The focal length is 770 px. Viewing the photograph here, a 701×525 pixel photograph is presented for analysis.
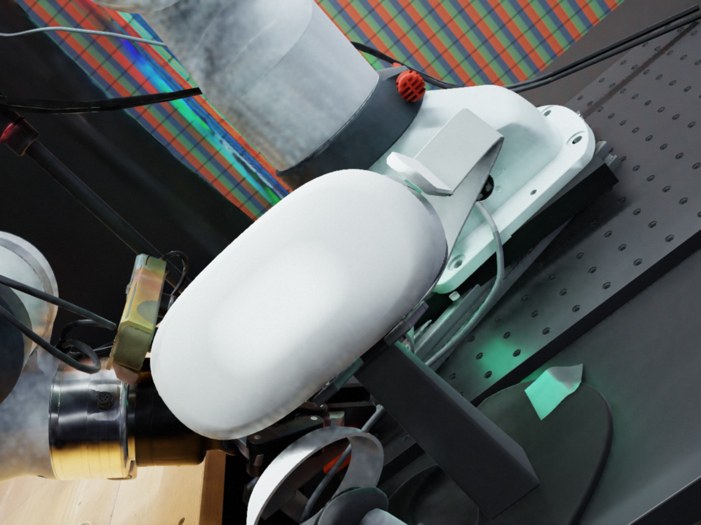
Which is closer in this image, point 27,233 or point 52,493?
point 52,493

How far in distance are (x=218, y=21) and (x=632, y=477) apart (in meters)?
0.420

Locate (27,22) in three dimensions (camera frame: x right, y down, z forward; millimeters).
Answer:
(-445, -332, 1067)

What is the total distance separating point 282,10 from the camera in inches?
21.70

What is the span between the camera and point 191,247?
1267 millimetres

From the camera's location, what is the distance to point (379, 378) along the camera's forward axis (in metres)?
0.457

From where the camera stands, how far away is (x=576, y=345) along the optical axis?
0.523m

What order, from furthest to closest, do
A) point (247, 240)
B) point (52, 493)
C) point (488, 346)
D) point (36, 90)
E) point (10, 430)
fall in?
1. point (36, 90)
2. point (52, 493)
3. point (488, 346)
4. point (10, 430)
5. point (247, 240)

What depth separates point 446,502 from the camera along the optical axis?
1.648 ft

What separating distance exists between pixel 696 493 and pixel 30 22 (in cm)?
102.0

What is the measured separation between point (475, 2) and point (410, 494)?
3.403ft

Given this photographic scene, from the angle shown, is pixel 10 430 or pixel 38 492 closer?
pixel 10 430

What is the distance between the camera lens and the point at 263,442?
0.524 metres

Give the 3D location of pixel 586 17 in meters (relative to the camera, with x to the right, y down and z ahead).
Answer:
(0.416, -0.434, 1.367)

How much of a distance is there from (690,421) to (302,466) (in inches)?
11.44

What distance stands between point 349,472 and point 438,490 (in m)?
0.084

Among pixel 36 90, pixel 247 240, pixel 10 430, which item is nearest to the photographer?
pixel 247 240

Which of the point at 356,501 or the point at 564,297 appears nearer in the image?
the point at 356,501

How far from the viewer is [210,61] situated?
1.875 feet

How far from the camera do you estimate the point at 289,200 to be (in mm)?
384

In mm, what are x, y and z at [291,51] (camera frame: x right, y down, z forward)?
(-42, -148, 544)

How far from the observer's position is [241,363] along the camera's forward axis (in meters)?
0.387

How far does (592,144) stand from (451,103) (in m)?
0.110
